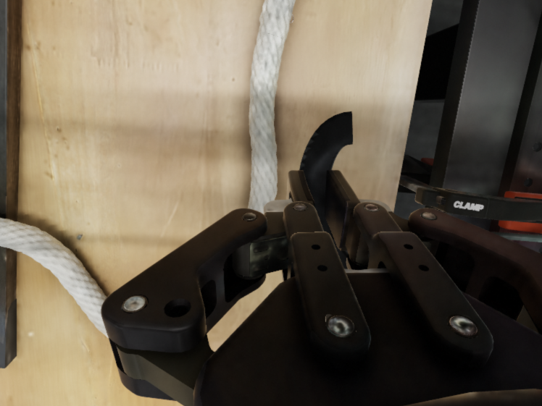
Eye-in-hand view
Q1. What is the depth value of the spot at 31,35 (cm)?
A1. 21.8

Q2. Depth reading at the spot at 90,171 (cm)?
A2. 24.4

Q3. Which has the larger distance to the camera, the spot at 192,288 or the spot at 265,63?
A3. spot at 265,63

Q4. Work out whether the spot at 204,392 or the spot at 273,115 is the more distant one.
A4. spot at 273,115

